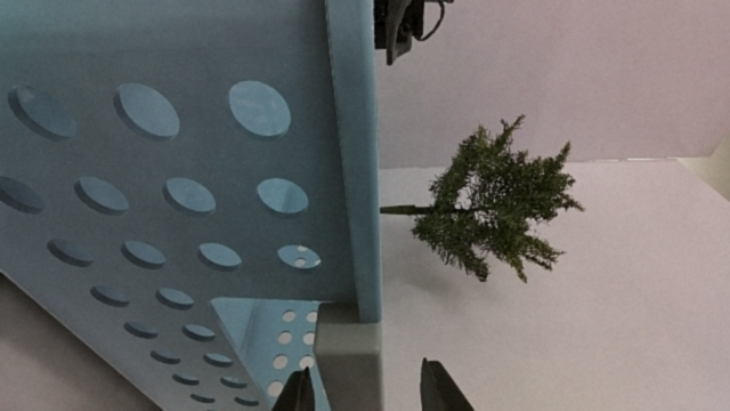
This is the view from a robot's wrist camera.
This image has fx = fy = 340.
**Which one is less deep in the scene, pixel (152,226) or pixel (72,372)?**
pixel (152,226)

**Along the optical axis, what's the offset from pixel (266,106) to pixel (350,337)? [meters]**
-0.194 meters

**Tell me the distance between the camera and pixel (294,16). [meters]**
0.037 meters

